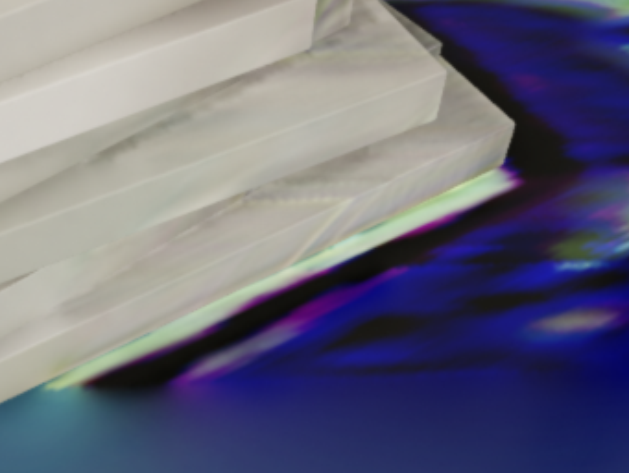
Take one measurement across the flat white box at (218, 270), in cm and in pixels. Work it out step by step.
Actual size: about 13.8 cm
Edges: (38, 386), (488, 99)
Apparent size = sqrt((488 - 38)^2 + (386 - 99)^2) = 534 px
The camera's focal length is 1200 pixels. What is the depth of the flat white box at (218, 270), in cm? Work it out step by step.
Depth = focal length * actual size / apparent size = 1200 * 13.8 / 534 = 31.0 cm
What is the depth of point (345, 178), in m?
0.296
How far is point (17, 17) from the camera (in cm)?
21.7
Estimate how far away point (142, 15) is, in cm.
23.5
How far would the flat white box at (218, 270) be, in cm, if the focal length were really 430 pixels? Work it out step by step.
Depth = focal length * actual size / apparent size = 430 * 13.8 / 534 = 11.1 cm
